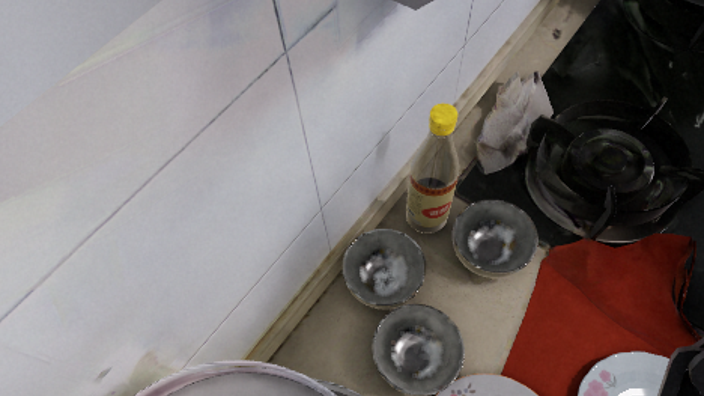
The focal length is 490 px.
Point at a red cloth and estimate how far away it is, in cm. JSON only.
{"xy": [594, 298], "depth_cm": 65.9}
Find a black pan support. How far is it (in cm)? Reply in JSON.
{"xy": [682, 169], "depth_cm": 66.3}
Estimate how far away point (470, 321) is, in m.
0.665
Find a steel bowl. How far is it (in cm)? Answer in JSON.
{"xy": [492, 237], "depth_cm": 71.3}
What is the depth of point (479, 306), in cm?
67.4
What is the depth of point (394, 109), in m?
0.600
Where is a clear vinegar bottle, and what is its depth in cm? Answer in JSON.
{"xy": [433, 169], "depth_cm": 59.3}
